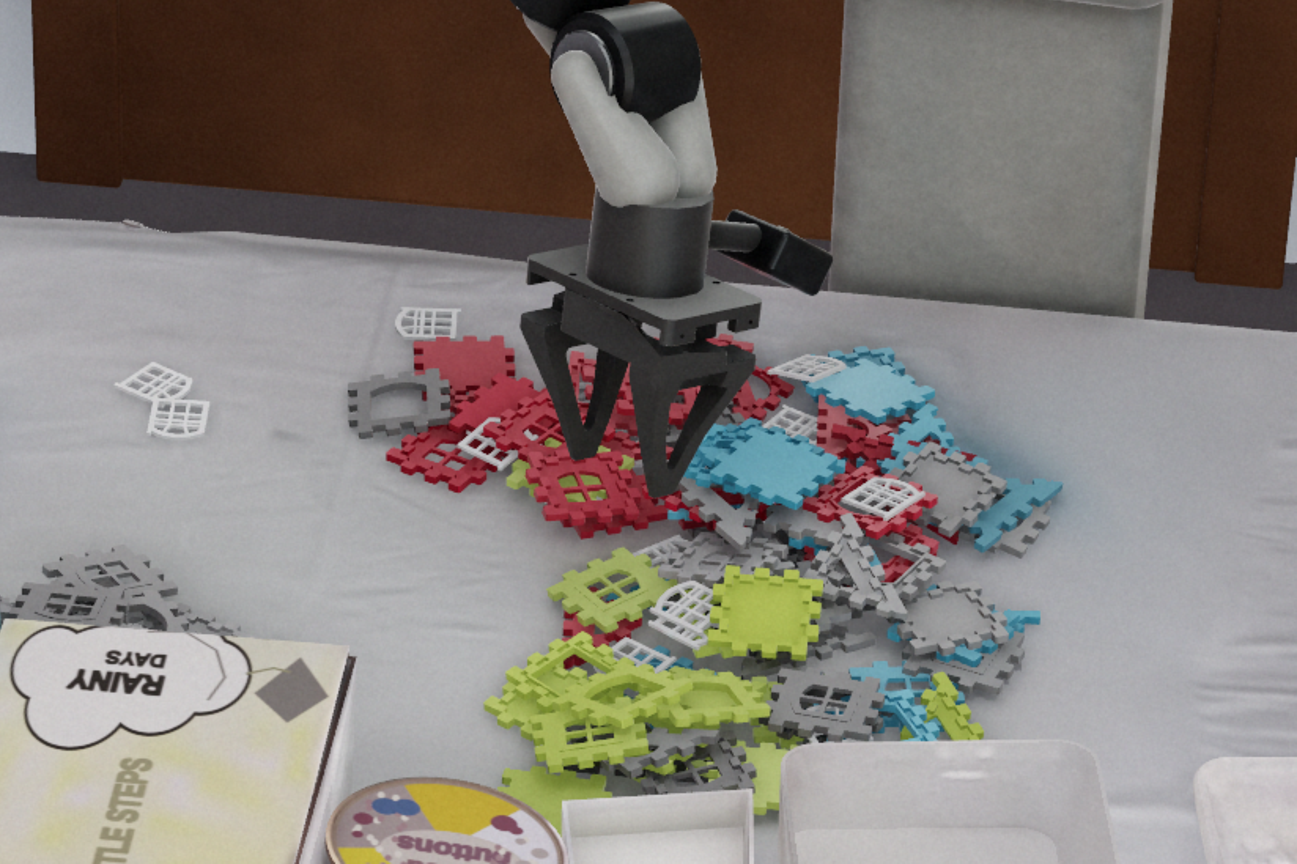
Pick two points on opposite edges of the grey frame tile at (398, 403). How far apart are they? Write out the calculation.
Actual size: about 5.3 cm
Edges: (349, 409), (449, 398)
Size in the image = sqrt((449 - 349)^2 + (409 - 398)^2) = 101 px
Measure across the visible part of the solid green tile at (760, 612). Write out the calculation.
Actual size: about 5.3 cm
Edges: (711, 609), (820, 616)
Size in the image = sqrt((820 - 711)^2 + (616 - 609)^2) = 109 px
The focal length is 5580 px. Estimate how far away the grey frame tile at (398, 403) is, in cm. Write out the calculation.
Depth = focal length * actual size / size in the image = 5580 * 5.3 / 101 = 292.8 cm
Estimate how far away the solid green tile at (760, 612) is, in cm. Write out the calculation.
Depth = focal length * actual size / size in the image = 5580 * 5.3 / 109 = 271.3 cm
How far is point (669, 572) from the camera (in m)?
2.743
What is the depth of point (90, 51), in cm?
447.6
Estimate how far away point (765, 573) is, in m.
2.722
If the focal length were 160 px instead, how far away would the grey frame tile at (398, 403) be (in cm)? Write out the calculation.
Depth = focal length * actual size / size in the image = 160 * 5.3 / 101 = 8.4 cm
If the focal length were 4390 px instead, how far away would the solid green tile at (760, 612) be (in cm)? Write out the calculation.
Depth = focal length * actual size / size in the image = 4390 * 5.3 / 109 = 213.5 cm
